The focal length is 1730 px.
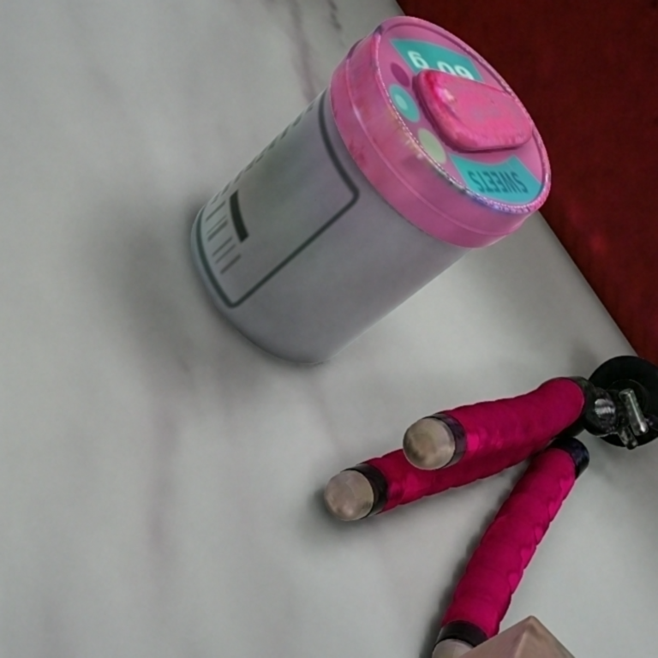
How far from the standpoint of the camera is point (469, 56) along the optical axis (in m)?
0.530

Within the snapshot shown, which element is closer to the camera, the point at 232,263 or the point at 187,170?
the point at 232,263

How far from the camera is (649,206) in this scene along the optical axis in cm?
67.5

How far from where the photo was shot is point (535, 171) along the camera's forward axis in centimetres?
51.8

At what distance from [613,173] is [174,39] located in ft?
0.622

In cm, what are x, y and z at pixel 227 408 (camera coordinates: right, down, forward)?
(-3.0, 2.3, 51.1)

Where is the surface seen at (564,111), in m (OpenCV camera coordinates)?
(0.094, -0.087, 0.688)

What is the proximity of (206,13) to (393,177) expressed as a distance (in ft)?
0.547

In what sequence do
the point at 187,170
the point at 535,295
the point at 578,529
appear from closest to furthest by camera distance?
the point at 187,170, the point at 578,529, the point at 535,295

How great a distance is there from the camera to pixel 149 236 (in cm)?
53.1

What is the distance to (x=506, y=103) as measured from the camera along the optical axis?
20.45 inches

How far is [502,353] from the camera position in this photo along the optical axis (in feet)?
2.059

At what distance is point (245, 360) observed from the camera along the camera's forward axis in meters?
0.529

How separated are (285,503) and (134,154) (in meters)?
0.125

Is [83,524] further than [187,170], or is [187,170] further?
[187,170]

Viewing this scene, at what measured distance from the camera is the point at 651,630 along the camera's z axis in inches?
23.40

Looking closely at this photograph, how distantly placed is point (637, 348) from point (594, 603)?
0.472 ft
